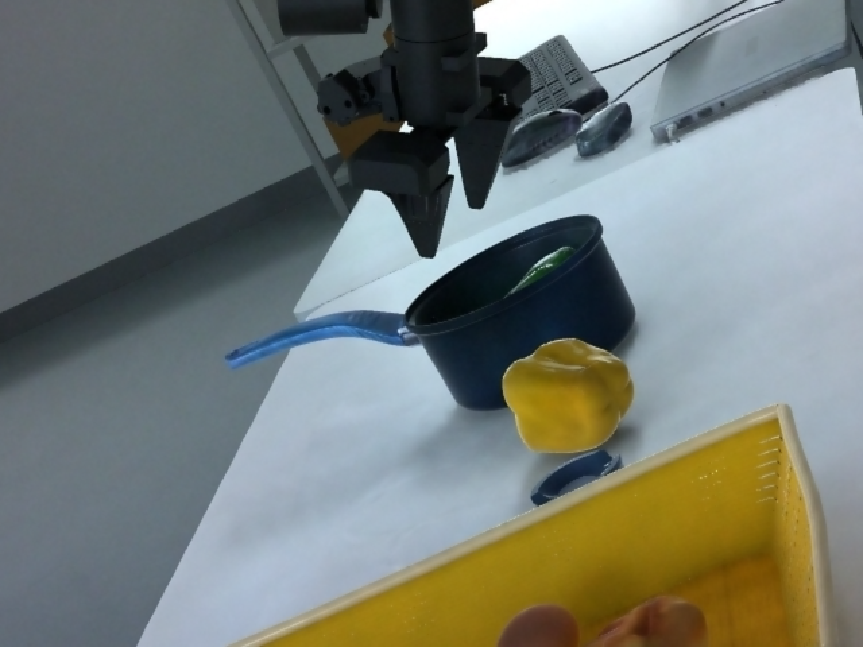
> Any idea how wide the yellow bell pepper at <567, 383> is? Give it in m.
0.09 metres
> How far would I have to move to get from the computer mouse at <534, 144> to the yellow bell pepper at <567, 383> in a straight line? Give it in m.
0.98 metres
